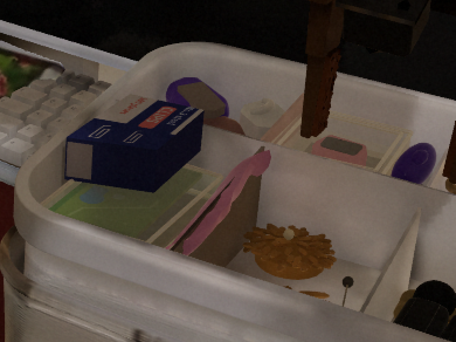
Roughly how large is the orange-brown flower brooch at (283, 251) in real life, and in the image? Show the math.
True size: about 4.2 cm
Opposite edges: (243, 249), (334, 254)
Apparent size = sqrt((334 - 243)^2 + (254 - 249)^2) = 91 px
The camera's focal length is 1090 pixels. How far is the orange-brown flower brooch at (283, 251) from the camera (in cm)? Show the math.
Distance from the camera = focal length * true size / apparent size = 1090 * 4.2 / 91 = 50.3 cm
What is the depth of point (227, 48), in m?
0.595
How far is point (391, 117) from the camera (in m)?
0.564
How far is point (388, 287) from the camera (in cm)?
44.5
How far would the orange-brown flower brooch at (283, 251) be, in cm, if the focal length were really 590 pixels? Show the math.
Distance from the camera = focal length * true size / apparent size = 590 * 4.2 / 91 = 27.2 cm
